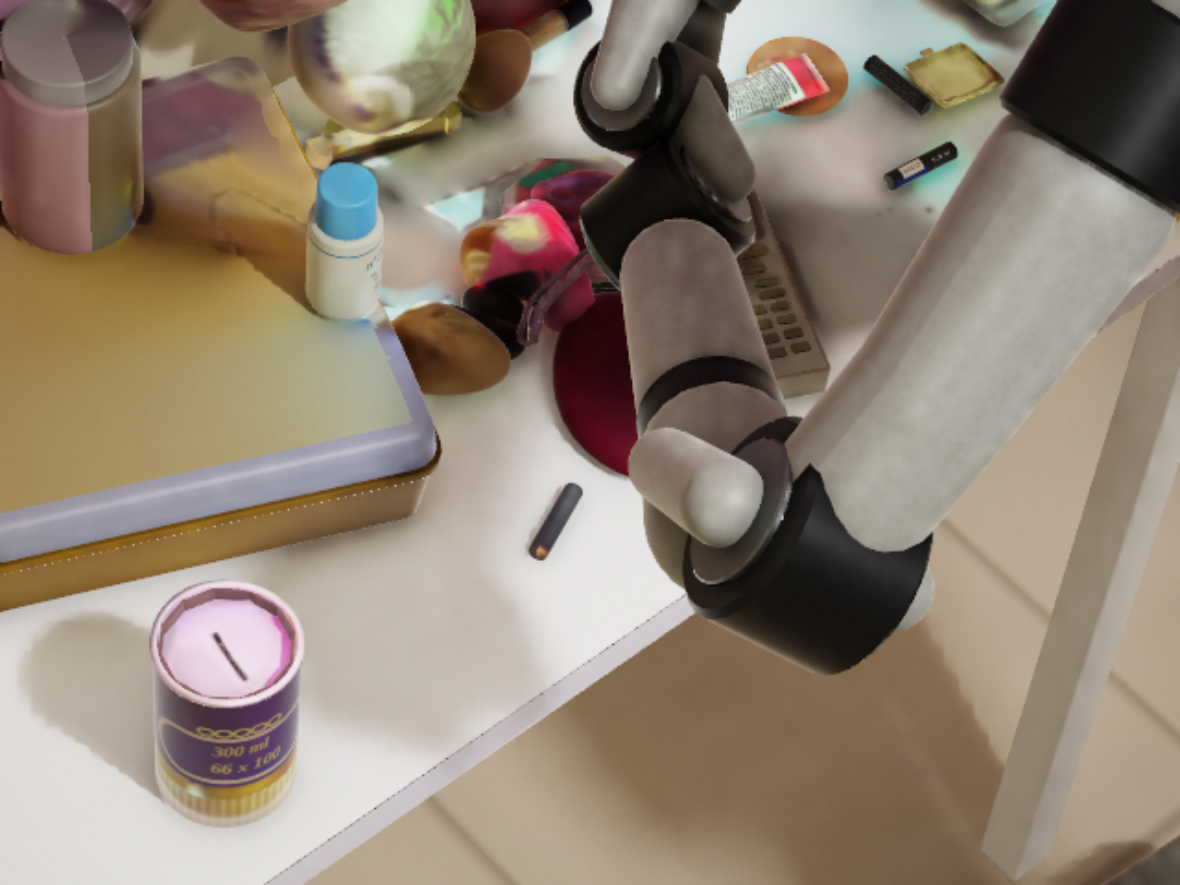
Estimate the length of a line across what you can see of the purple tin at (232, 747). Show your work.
Actual span ≈ 6.4 cm
Endpoints: (155, 746), (296, 748)
Apparent span = √((296 - 155)² + (748 - 746)²) = 141 px
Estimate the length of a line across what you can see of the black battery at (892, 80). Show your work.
Actual span ≈ 4.5 cm
Endpoints: (866, 59), (929, 110)
Apparent span = √((929 - 866)² + (110 - 59)²) = 81 px
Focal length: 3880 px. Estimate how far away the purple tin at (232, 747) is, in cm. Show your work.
Distance from the camera = focal length · actual span / apparent span = 3880 · 6.4 / 141 = 176.1 cm
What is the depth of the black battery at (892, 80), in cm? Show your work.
Distance from the camera = focal length · actual span / apparent span = 3880 · 4.5 / 81 = 215.6 cm
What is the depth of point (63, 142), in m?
1.826
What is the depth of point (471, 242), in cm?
197.2
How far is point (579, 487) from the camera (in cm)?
190.8
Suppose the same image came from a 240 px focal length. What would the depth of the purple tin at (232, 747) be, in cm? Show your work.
Distance from the camera = focal length · actual span / apparent span = 240 · 6.4 / 141 = 10.9 cm
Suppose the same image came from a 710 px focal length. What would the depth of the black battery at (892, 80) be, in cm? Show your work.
Distance from the camera = focal length · actual span / apparent span = 710 · 4.5 / 81 = 39.4 cm
